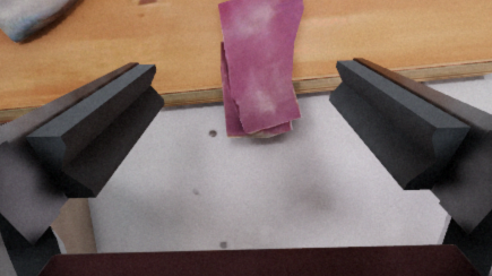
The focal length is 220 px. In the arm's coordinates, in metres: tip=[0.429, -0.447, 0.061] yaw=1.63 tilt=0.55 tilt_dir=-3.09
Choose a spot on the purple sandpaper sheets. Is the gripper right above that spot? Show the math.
Purple sandpaper sheets: pixel (265, 55)
Going straight down, the gripper lands at: (246, 90)
Offset right in the image ≈ 0.015 m
Offset up in the image ≈ 0.025 m
Image right, in the arm's axes = (cos(yaw), sin(yaw)) = (cos(1.63), sin(1.63)) = (-0.059, 0.998)
Image up, in the arm's axes = (-sin(yaw), cos(yaw)) = (-0.998, -0.059)
Move = offset right * image right + offset up * image up = 0.015 * (-0.059, 0.998) + 0.025 * (-0.998, -0.059) = (-0.026, 0.013) m
Target = tip + move = (0.429, -0.447) + (-0.026, 0.013) = (0.403, -0.434) m
Length of the move = sqrt((-0.026)^2 + 0.013^2) = 0.029 m
Lined up (within 0.02 m)? 0.029 >= 0.02, so no
